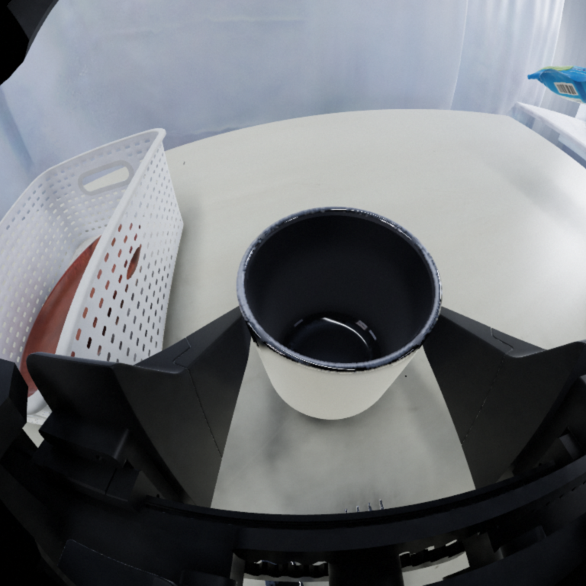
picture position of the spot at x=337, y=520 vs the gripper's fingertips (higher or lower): lower
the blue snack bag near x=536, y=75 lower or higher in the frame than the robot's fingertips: higher
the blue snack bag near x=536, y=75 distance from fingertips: 0.318 metres
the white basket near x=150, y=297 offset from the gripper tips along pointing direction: 0.042 metres
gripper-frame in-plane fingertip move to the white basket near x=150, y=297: left 0.103 metres, then down 0.013 metres
